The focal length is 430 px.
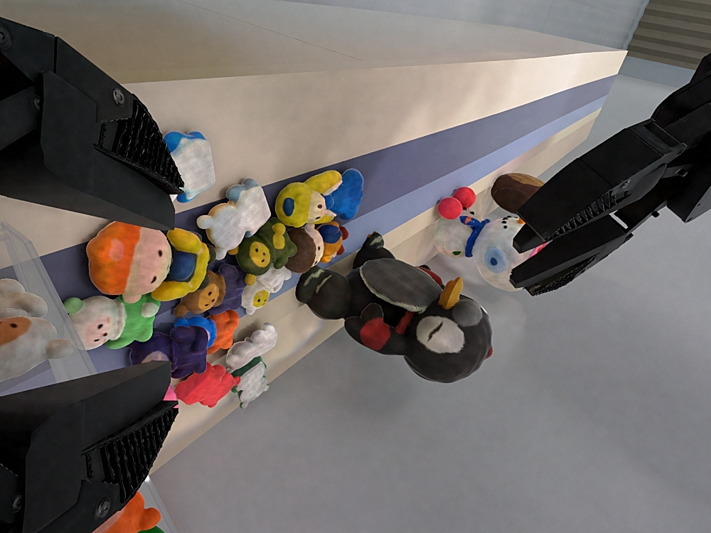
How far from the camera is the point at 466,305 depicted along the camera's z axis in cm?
40.2

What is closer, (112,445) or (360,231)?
(112,445)

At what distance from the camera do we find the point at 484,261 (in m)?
0.62

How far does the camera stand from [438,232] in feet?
2.24

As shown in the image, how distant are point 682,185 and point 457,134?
14.07 inches

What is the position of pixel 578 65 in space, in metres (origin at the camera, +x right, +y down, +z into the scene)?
(0.538, -0.484, 1.025)

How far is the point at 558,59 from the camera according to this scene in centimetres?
85.4

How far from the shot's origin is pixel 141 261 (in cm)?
23.8

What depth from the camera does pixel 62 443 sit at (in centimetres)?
10.6

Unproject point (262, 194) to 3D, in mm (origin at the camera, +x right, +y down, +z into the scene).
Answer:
(-67, -52, 306)

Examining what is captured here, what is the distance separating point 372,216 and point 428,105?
5.58 inches

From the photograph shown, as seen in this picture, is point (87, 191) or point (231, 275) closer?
point (87, 191)

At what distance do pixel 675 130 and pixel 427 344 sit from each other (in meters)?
0.24

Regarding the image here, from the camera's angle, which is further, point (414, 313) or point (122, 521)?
point (414, 313)

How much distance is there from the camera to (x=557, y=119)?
111.0cm

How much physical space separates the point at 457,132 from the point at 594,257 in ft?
1.13

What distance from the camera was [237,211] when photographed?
29.5cm
